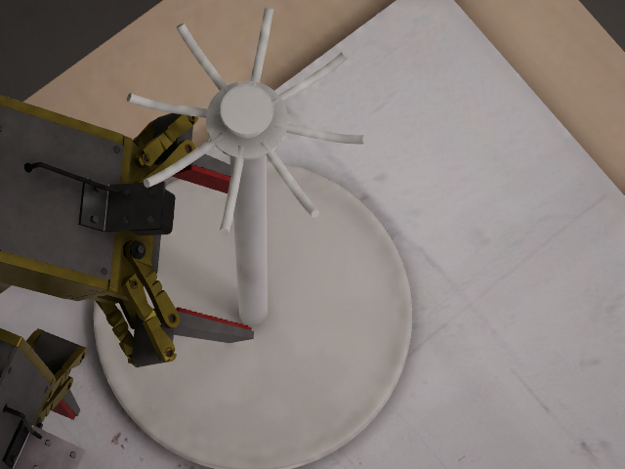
- how far away is the surface at <566, 316> from the camera in this shot
Roughly is fine.
- 1.5 m
- distance camera the surface at <310, 155>
Roughly is fine.
- 1.5 m
- Find the real distance, not the image one, between the surface at <310, 155> and the surface at <31, 388>. Roughly is fine.
- 0.3 m
- The surface at <69, 412>: more than 0.83 m from the lens or not? Answer yes or no.
- Yes
- How far is the surface at <164, 354> from where the picture was taken? Roughly is fine.
- 1.2 m
